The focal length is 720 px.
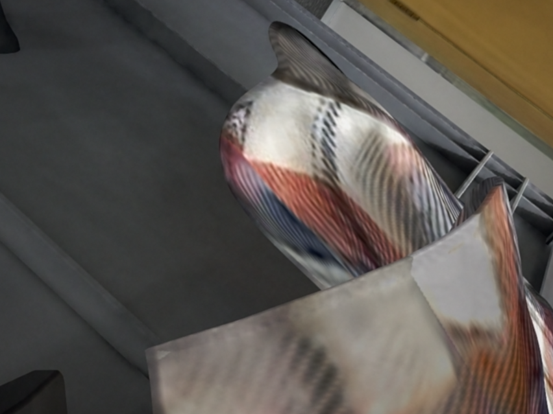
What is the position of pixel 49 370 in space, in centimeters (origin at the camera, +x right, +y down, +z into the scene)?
(-3.3, 2.4, 10.5)

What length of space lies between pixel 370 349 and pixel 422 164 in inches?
6.26

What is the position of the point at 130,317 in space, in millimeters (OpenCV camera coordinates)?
(-40, 30, 197)

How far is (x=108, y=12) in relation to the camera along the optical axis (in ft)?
1.223

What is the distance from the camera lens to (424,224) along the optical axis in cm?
23.2

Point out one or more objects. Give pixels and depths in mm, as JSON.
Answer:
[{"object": "plaid shirt", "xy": [403, 343], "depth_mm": 88}]

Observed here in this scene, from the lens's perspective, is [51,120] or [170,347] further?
[51,120]

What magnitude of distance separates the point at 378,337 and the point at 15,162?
185mm

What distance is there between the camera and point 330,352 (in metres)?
0.085

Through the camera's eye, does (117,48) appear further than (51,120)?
Yes

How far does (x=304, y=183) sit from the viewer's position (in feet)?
0.794

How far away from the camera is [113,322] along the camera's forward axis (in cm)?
19.9

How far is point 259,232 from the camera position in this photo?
0.288 meters

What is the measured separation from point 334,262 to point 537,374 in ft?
0.385

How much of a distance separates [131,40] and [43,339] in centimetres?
20.9

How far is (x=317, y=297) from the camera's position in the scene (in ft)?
0.276

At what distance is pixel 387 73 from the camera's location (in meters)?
0.536

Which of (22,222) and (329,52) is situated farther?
(329,52)
